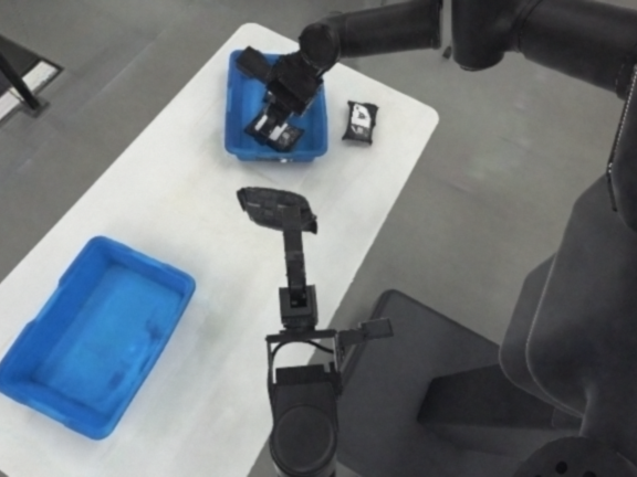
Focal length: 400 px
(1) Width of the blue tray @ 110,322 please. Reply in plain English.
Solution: The blue tray @ 110,322 is roughly 24.3cm across.
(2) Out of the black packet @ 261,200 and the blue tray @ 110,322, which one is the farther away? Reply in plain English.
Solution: Between the black packet @ 261,200 and the blue tray @ 110,322, the greater distance from the camera belongs to the blue tray.
